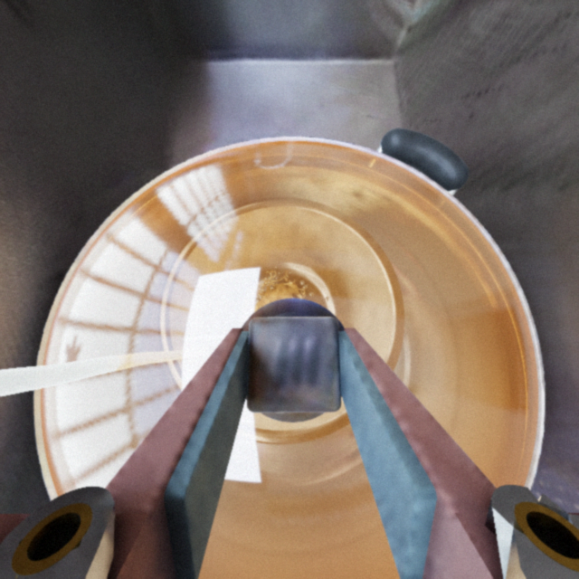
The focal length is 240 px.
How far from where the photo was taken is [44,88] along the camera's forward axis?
16.7cm

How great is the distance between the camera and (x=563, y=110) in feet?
0.484

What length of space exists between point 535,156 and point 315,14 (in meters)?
0.326

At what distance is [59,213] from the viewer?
175 millimetres

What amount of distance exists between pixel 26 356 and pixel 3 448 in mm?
51

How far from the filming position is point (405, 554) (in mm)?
37

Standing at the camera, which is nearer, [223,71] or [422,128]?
[422,128]

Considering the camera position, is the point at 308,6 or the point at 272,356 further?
the point at 308,6

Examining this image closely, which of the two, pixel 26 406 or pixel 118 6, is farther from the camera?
pixel 118 6

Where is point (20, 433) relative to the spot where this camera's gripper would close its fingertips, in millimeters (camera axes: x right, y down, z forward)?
(-169, 64, 55)

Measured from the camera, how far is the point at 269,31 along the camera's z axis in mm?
320

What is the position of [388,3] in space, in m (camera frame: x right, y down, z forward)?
(0.123, -0.355, 0.295)

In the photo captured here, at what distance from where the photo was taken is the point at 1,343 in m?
0.140

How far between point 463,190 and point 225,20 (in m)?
0.366

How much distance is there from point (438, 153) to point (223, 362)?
21.4 centimetres

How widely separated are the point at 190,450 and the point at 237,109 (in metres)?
0.413

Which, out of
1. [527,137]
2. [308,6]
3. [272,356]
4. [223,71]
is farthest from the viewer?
[223,71]

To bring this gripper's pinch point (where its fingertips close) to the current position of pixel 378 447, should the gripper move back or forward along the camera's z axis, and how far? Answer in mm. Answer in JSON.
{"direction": "back", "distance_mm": 44}

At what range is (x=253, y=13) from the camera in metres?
0.303

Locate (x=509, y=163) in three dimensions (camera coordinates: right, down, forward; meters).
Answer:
(0.168, -0.096, 0.182)

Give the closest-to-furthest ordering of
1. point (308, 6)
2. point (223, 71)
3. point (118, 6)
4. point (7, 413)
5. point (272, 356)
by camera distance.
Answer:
point (272, 356)
point (7, 413)
point (118, 6)
point (308, 6)
point (223, 71)

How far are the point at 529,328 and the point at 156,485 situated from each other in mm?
213

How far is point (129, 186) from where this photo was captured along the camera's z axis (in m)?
0.247

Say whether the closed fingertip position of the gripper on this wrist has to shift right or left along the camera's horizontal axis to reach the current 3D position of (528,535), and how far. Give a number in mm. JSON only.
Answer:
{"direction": "right", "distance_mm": 23}

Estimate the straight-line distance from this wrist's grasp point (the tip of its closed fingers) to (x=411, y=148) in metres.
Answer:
0.188

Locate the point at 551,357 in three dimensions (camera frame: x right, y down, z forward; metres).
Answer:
(0.170, 0.044, 0.154)

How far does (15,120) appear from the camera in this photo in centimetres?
14.9
